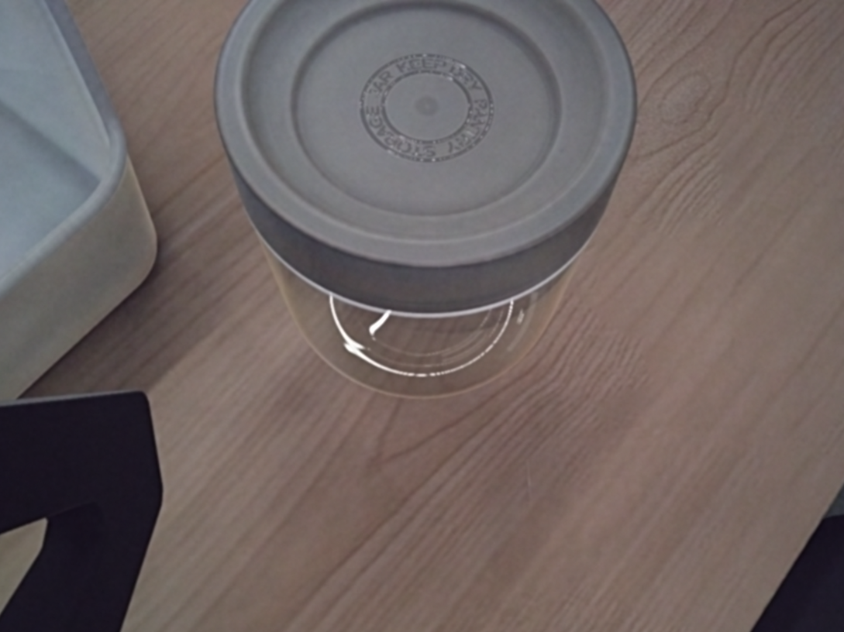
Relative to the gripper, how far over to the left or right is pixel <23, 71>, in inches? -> 4.9 inches to the left
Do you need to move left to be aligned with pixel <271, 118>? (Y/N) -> Y
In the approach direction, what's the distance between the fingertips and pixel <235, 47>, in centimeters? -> about 7.6 centimeters
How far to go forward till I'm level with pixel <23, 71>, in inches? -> about 5.2 inches
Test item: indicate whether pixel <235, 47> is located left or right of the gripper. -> left
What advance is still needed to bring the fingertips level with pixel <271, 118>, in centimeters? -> about 7.1 centimeters
